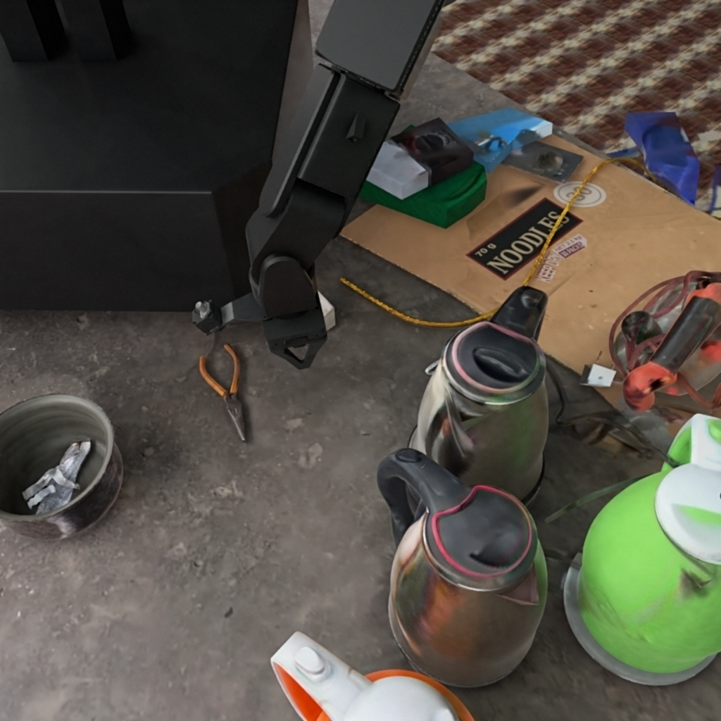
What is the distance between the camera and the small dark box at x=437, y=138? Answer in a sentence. That's 123.6 centimeters.
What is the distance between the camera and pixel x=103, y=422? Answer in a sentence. That's 92.1 centimeters.
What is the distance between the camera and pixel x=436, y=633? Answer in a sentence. That's 72.2 centimeters.
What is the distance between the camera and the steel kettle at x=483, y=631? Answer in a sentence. That's 70.2 centimeters.
